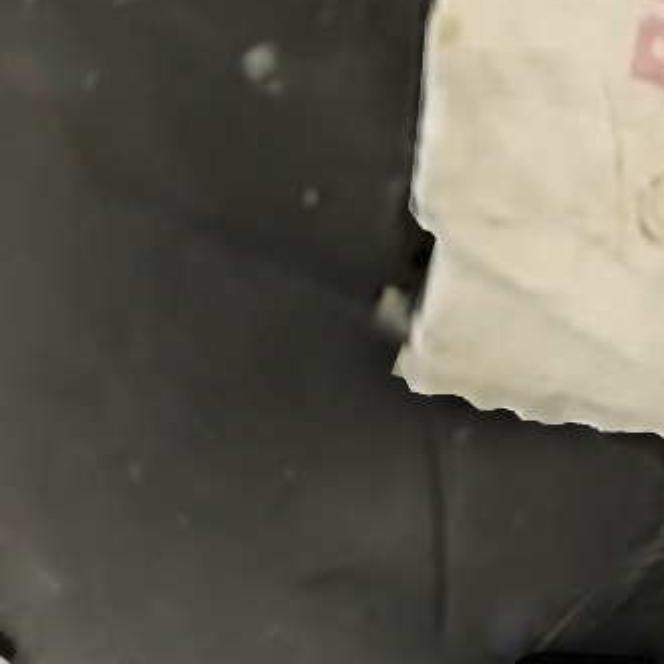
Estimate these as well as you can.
Pixel [538, 312] and pixel [445, 433]: which of them is farther from the lens?
pixel [445, 433]
Give me the depth of pixel [79, 304]. Report lengths in cm. Just the number.
16.0
Now determine: pixel [544, 495] or pixel [333, 87], which is farther from the camera?
pixel [544, 495]
how far away is pixel [335, 15] from the camera in this shot
Report lengths in cm. Just the number.
14.9
If you measured straight from pixel [79, 304] to pixel [335, 15] with a ruler, what would you get (cm)? Just the number.
10.0
What's the range from the camera to pixel [391, 337] (cm)? Just the number.
17.0
What distance separates pixel [391, 337] from pixel [333, 87] (cm)? Just the number.
6.6
